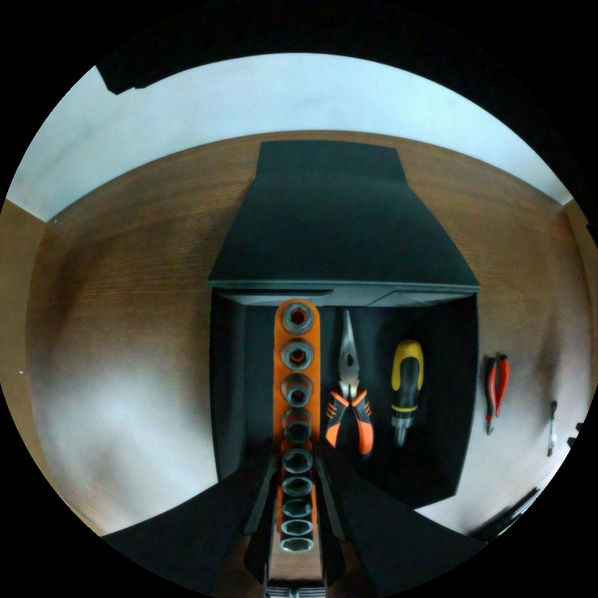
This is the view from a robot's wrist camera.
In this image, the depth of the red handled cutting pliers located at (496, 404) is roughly seven inches.
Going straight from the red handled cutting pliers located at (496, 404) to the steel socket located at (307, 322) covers twelve inches.
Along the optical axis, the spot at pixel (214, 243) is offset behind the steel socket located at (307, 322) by six inches.
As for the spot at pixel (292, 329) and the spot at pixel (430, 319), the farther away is the spot at pixel (430, 319).
